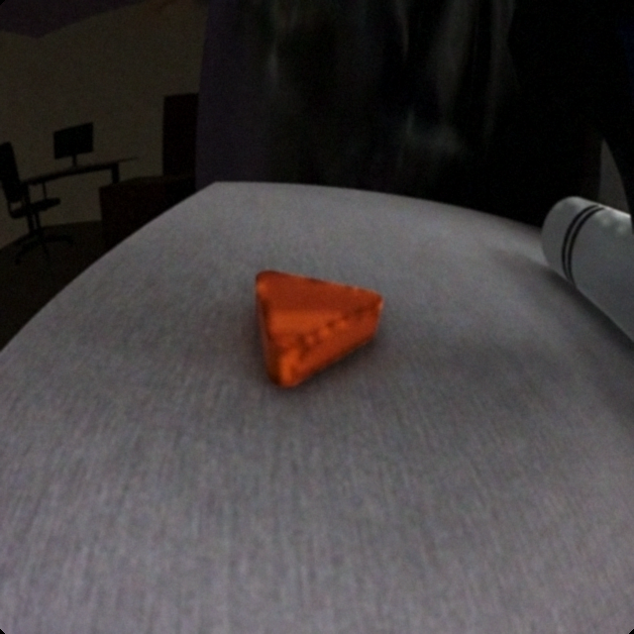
Less than 0.1 meters from the camera: is that where the orange block near 293,339 is? Yes or no? -> yes
Depth of pixel 115,253 from the viewer in metres? -> about 0.140 meters
Kindly provide the distance between the orange block near 293,339 and pixel 426,223. I need it in metres. -> about 0.245 meters
How far away from the viewer does pixel 374,415 sit in metres? -> about 0.068 meters
Estimate how far from the lens pixel 419,374 is. I need it in metres. -> about 0.082 meters
What is the depth value of pixel 277,221 in metres? -> about 0.209 meters
